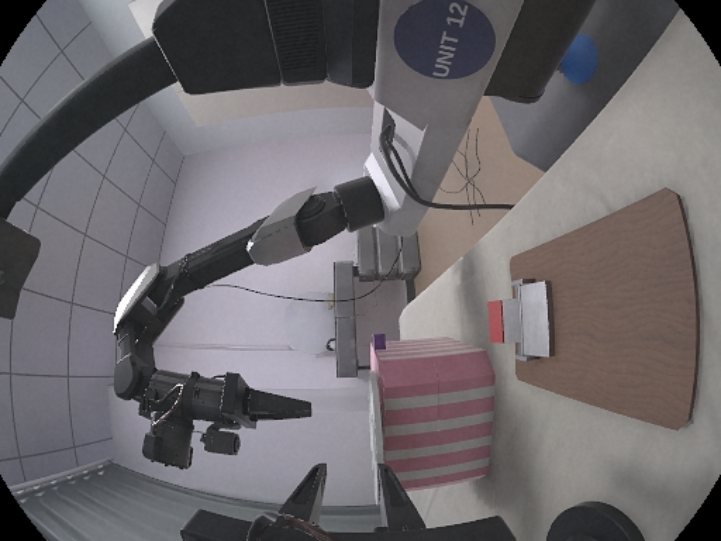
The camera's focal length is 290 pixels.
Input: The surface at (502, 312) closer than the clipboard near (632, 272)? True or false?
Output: False
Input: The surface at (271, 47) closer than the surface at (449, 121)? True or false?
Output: True
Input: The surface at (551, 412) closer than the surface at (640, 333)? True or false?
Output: False
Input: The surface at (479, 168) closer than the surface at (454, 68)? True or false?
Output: False
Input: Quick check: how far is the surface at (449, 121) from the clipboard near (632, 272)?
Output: Around 196 mm
